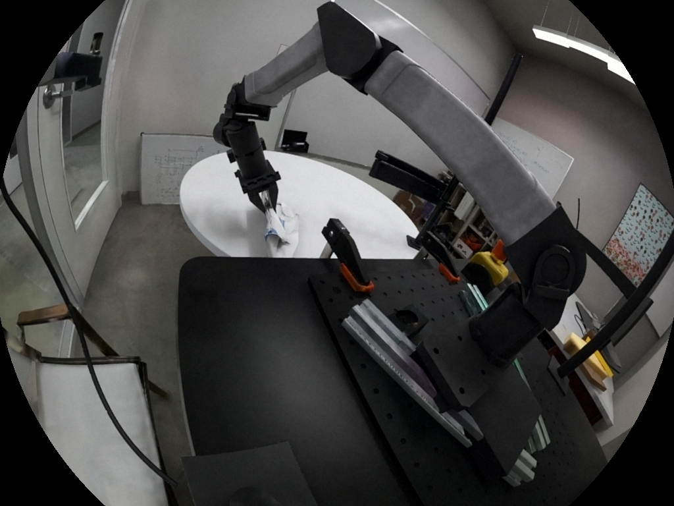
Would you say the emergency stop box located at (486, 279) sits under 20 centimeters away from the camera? nope
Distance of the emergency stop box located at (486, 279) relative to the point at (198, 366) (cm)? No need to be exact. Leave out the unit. 47
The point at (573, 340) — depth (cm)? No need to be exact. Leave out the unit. 59
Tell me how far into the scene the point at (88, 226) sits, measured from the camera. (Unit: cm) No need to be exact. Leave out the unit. 78
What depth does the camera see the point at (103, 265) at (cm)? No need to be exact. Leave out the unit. 90
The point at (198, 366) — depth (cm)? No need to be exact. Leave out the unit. 14
